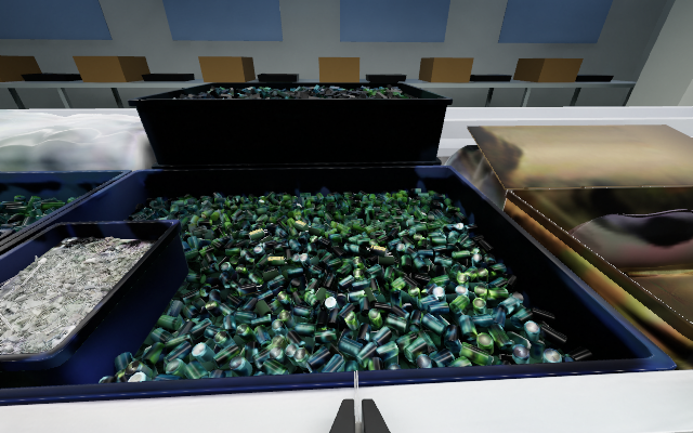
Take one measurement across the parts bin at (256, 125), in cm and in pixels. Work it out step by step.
Actual span ≈ 36.4 cm
Edge pixels: (142, 125), (442, 125)
Span in the image = 442 − 142 = 300 px
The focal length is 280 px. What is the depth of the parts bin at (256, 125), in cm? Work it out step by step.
Distance from the camera = focal length × actual span / span in the image = 280 × 36.4 / 300 = 34.0 cm
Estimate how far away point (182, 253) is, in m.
0.237
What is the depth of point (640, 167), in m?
0.312
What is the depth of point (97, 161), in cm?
33.6
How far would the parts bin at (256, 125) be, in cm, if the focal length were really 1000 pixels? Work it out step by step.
Distance from the camera = focal length × actual span / span in the image = 1000 × 36.4 / 300 = 121.3 cm
